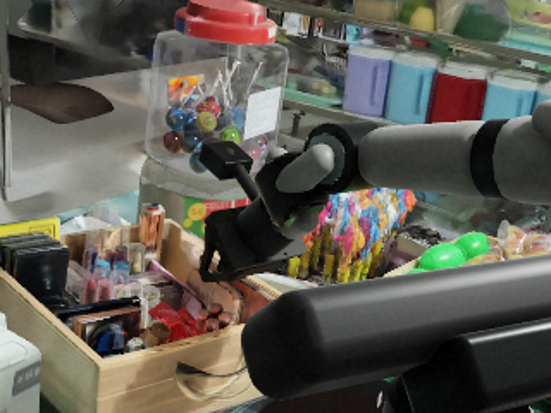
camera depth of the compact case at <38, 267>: 99 centimeters
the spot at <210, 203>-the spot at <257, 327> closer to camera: the spot at <257, 327>
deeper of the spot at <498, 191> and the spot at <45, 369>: the spot at <45, 369>
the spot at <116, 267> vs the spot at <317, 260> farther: the spot at <317, 260>
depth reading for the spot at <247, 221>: 95 centimeters
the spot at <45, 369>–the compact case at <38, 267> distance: 12 centimeters
